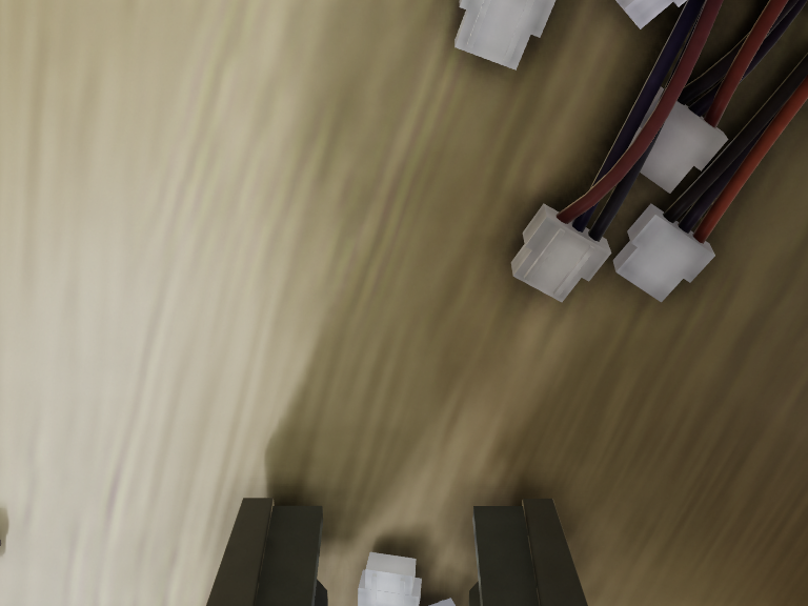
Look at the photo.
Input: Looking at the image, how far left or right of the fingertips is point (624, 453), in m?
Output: 0.035 m right, roughly.
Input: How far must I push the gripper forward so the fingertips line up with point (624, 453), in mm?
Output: It's 9 mm.
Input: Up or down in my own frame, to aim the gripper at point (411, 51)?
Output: It's up in the gripper's frame.
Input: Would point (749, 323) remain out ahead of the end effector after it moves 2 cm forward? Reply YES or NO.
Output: NO
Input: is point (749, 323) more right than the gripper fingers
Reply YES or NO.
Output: YES
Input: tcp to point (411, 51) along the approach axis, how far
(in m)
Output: 0.009 m along the approach axis.
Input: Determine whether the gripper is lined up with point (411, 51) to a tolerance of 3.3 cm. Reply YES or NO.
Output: NO
